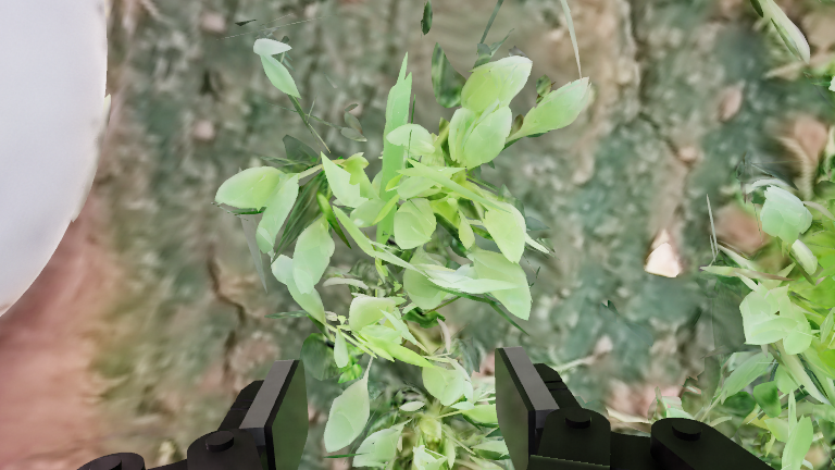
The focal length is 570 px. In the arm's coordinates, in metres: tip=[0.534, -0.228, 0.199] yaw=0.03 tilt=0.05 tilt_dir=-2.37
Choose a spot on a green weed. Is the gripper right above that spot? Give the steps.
Green weed: at (341, 356)
Where the gripper would land: (406, 269)
Error right in the image ≈ -0.026 m
Error up in the image ≈ -0.019 m
Image right, in the arm's axes = (cos(yaw), sin(yaw)) = (cos(0.03), sin(0.03)) = (1.000, 0.030)
Image up, in the arm's axes = (-sin(yaw), cos(yaw)) = (-0.030, 1.000)
Move = error right * image right + error up * image up = -0.026 * (1.000, 0.030) + (-0.019) * (-0.030, 1.000) = (-0.025, -0.020) m
New position = tip + move = (0.534, -0.228) + (-0.025, -0.020) = (0.509, -0.248) m
Length of the move = sqrt((-0.025)^2 + (-0.020)^2) = 0.032 m
Lined up (within 0.02 m)? 0.032 >= 0.02, so no
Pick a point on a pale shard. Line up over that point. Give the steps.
Pale shard: at (665, 260)
Where the gripper would land: (406, 269)
Error right in the image ≈ 0.110 m
Error up in the image ≈ 0.005 m
Image right, in the arm's axes = (cos(yaw), sin(yaw)) = (cos(0.03), sin(0.03)) = (1.000, 0.030)
Image up, in the arm's axes = (-sin(yaw), cos(yaw)) = (-0.030, 1.000)
Move = error right * image right + error up * image up = 0.110 * (1.000, 0.030) + 0.005 * (-0.030, 1.000) = (0.110, 0.008) m
New position = tip + move = (0.534, -0.228) + (0.110, 0.008) = (0.644, -0.220) m
Length of the move = sqrt(0.110^2 + 0.008^2) = 0.110 m
Lined up to begin with (within 0.02 m)? 0.110 >= 0.02, so no
